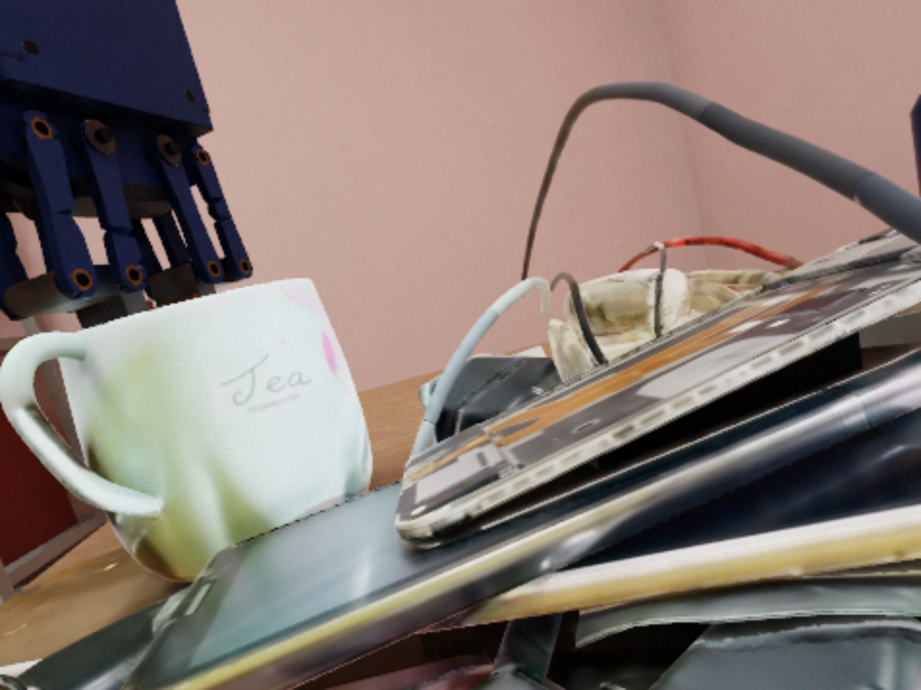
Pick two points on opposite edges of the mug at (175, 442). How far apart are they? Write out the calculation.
Physical size ≈ 9.1 cm
Opposite edges: (52, 473), (356, 397)
Size in the image = sqrt((356 - 52)^2 + (473 - 397)^2) = 313 px
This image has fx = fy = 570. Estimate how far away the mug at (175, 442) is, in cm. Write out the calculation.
Distance from the camera = focal length * physical size / size in the image = 570 * 9.1 / 313 = 16.6 cm
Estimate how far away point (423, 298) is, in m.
1.28
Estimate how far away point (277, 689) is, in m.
0.08
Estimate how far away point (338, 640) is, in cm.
8.3
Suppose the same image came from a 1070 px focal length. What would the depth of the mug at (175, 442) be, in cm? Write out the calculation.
Distance from the camera = focal length * physical size / size in the image = 1070 * 9.1 / 313 = 31.1 cm
